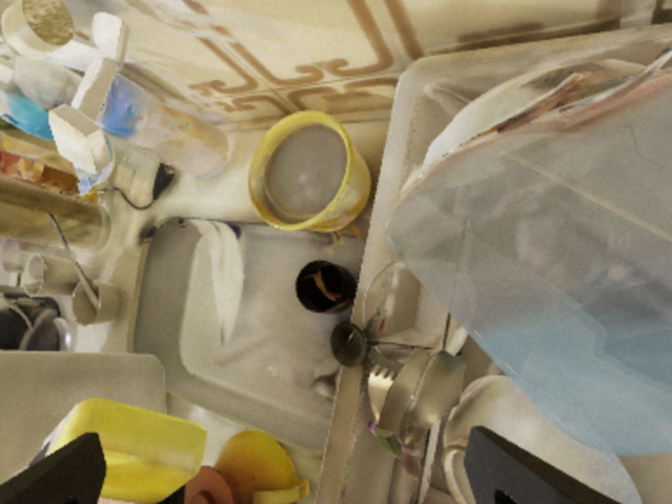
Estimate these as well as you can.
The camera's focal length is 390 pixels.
**From the wrist camera view, how far is the utensil @ (433, 402) from the fingertips? (in millimeters)**
Around 198 mm.

**From the wrist camera view, how far is the yellow cup @ (292, 172) from the fingertips? (in millimeters)**
Around 340 mm.

**From the wrist camera view, how far is pixel (303, 146) from the fingertips? (in millimeters)**
Around 350 mm.

